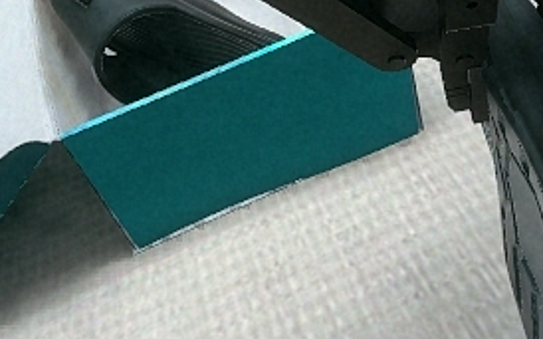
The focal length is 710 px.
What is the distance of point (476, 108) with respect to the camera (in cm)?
21.8

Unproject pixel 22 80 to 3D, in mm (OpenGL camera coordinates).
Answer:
(-150, 54, -425)

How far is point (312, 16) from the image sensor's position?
17.1 centimetres

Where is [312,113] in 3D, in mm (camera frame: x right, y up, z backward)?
(23, 32, -406)

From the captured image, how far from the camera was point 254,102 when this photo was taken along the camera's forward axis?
0.389m

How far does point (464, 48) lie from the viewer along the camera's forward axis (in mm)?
187

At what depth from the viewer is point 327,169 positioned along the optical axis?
43.7 centimetres

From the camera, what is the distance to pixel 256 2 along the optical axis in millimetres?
603

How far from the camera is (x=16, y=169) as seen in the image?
0.355 metres

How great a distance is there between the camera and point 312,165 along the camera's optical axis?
432 millimetres

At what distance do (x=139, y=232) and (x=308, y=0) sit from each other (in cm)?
28.1

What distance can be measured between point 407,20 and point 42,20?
366mm

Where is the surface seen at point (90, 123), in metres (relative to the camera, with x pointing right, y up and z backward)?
(-0.093, 0.024, -0.363)

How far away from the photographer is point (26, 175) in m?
0.363
